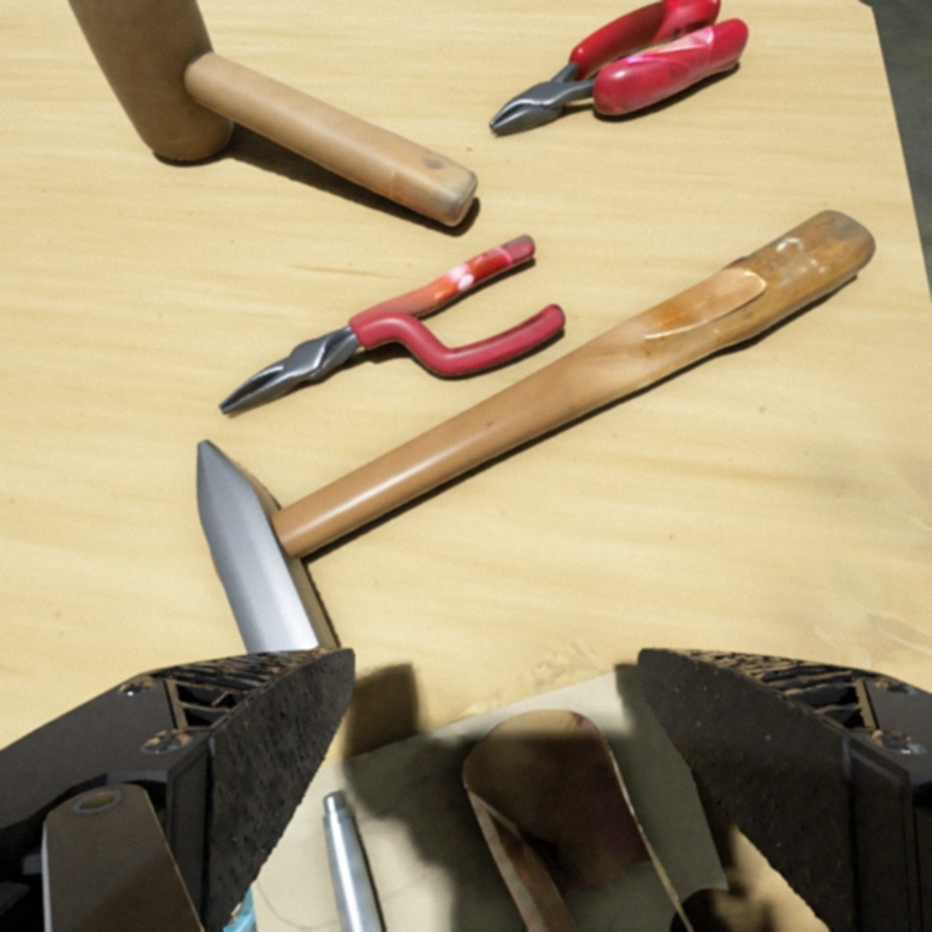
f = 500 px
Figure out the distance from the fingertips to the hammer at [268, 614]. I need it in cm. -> Estimated at 9cm.
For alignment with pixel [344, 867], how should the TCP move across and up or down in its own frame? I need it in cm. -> It's 5cm to the left and 7cm down in the gripper's frame.
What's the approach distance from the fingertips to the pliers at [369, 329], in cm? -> 7cm ahead.
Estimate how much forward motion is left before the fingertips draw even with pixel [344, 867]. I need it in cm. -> 2cm or so.
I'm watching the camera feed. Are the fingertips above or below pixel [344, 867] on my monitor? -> In the photo, the fingertips are above pixel [344, 867].
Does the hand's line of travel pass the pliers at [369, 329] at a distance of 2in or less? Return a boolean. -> false
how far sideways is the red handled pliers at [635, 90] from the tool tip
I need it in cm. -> I'd say 9cm to the right.
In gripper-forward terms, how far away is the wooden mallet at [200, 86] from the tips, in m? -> The wooden mallet at [200, 86]: 0.10m.
